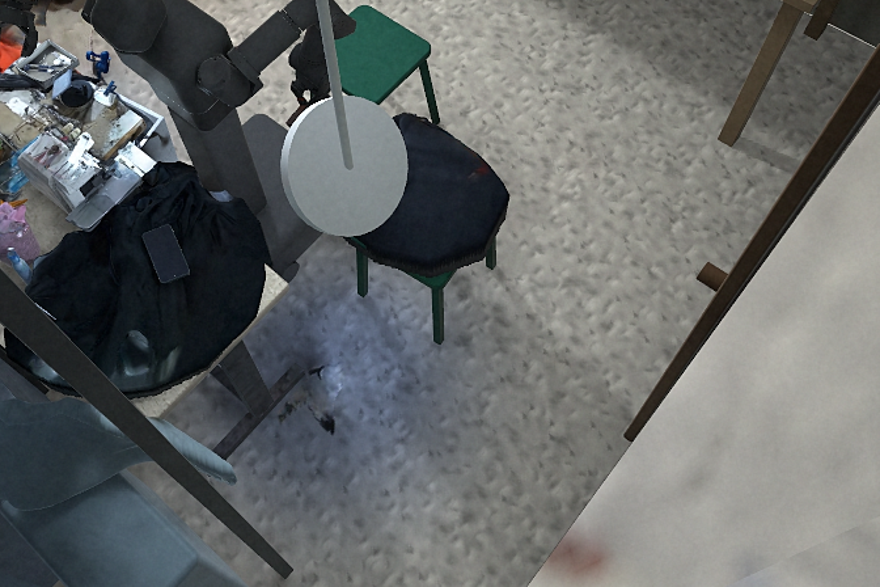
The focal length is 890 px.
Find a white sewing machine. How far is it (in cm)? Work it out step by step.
Location: (76, 168)
Edge pixels: (34, 141), (87, 195)
Size in pixels = sqrt((87 - 34)^2 + (195 - 141)^2) = 76 px
Physical size ≈ 19.6 cm
Distance = focal length * physical size / size in pixels = 890 * 19.6 / 76 = 229.5 cm
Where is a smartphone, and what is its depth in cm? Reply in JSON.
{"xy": [166, 258], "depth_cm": 227.0}
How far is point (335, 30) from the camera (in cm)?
221.0
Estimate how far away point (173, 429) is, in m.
2.116
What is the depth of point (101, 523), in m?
2.101
